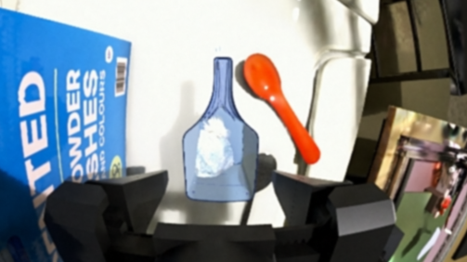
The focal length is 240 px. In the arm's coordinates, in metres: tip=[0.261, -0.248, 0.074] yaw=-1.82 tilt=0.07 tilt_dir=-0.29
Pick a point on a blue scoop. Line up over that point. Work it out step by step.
Blue scoop: at (218, 174)
Spot straight below the gripper: (221, 149)
Error right in the picture ≈ -0.003 m
Error up in the picture ≈ -0.025 m
Picture right, in the arm's axes = (cos(yaw), sin(yaw)) = (cos(-1.82), sin(-1.82)) = (-0.247, -0.969)
Picture up, in the arm's axes = (-sin(yaw), cos(yaw)) = (0.969, -0.247)
Move = error right × picture right + error up × picture up = -0.003 × (-0.247, -0.969) + (-0.025) × (0.969, -0.247) = (-0.023, 0.009) m
Goal = tip + move = (0.261, -0.248) + (-0.023, 0.009) = (0.238, -0.239) m
Distance to move = √((-0.023)² + 0.009²) = 0.025 m
Lined up already (within 0.02 m)? 0.025 ≥ 0.02, so no
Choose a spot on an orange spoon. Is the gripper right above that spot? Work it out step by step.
Orange spoon: at (258, 74)
Spot straight below the gripper: (221, 149)
Error right in the picture ≈ 0.040 m
Error up in the picture ≈ 0.080 m
Picture right, in the arm's axes = (cos(yaw), sin(yaw)) = (cos(-1.82), sin(-1.82)) = (-0.247, -0.969)
Picture up, in the arm's axes = (-sin(yaw), cos(yaw)) = (0.969, -0.247)
Move = error right × picture right + error up × picture up = 0.040 × (-0.247, -0.969) + 0.080 × (0.969, -0.247) = (0.068, -0.059) m
Goal = tip + move = (0.261, -0.248) + (0.068, -0.059) = (0.329, -0.307) m
Distance to move = √(0.068² + (-0.059)²) = 0.090 m
Lined up (within 0.02 m)? 0.090 ≥ 0.02, so no
